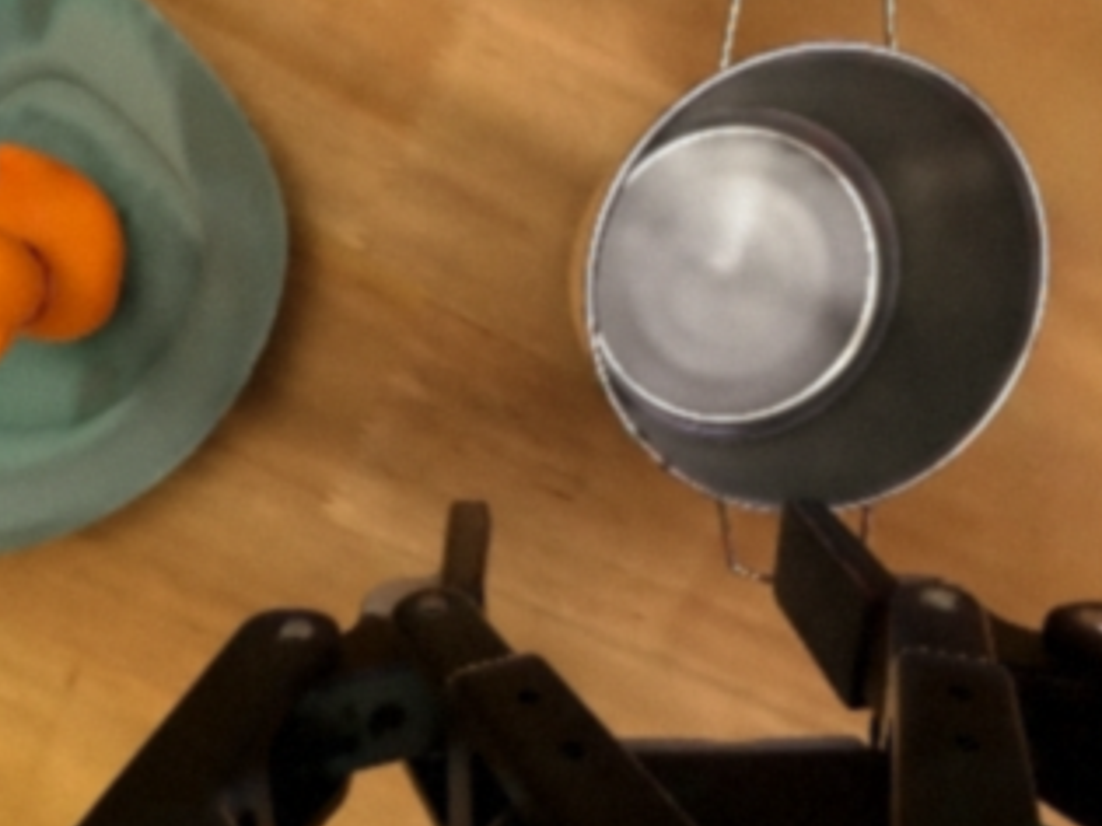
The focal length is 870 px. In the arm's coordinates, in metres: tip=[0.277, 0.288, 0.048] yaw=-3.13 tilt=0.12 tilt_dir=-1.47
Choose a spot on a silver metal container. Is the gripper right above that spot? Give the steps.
Silver metal container: pixel (911, 281)
Going straight down, the gripper lands at: (584, 440)
Gap right in the image ≈ 0.085 m
Gap up in the image ≈ 0.046 m
Image right, in the arm's axes = (cos(yaw), sin(yaw)) = (cos(-3.13), sin(-3.13)) = (-1.000, -0.012)
Image up, in the arm's axes = (-sin(yaw), cos(yaw)) = (0.012, -1.000)
Move = gap right · image right + gap up · image up = 0.085 · (-1.000, -0.012) + 0.046 · (0.012, -1.000) = (-0.084, -0.047) m
Goal = tip + move = (0.277, 0.288) + (-0.084, -0.047) = (0.193, 0.241) m
Length of the move = √((-0.084)² + (-0.047)²) = 0.096 m
Lined up (within 0.02 m)? 0.096 ≥ 0.02, so no
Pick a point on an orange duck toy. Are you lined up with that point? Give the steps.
Orange duck toy: pixel (57, 260)
Going straight down, the gripper lands at: (584, 440)
Gap right in the image ≈ -0.135 m
Gap up in the image ≈ 0.054 m
Image right, in the arm's axes = (cos(yaw), sin(yaw)) = (cos(-3.13), sin(-3.13)) = (-1.000, -0.012)
Image up, in the arm's axes = (-sin(yaw), cos(yaw)) = (0.012, -1.000)
Move = gap right · image right + gap up · image up = -0.135 · (-1.000, -0.012) + 0.054 · (0.012, -1.000) = (0.136, -0.052) m
Goal = tip + move = (0.277, 0.288) + (0.136, -0.052) = (0.413, 0.236) m
Length of the move = √(0.136² + (-0.052)²) = 0.146 m
Lined up (within 0.02 m)? 0.146 ≥ 0.02, so no
